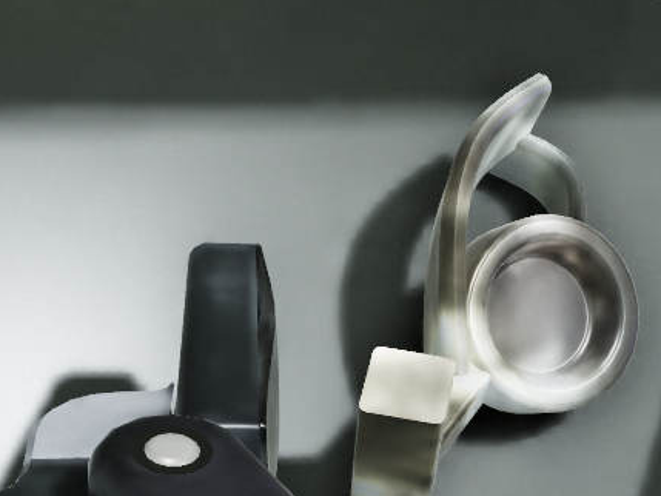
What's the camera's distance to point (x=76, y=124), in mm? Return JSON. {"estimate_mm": 195}
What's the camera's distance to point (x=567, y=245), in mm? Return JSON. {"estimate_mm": 177}
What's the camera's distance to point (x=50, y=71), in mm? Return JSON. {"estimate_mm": 199}
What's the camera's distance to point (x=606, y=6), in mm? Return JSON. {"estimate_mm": 211}
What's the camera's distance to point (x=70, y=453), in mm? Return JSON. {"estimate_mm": 126}
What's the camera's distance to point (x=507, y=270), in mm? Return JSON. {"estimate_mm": 177}
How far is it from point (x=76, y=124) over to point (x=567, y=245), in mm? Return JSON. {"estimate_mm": 62}
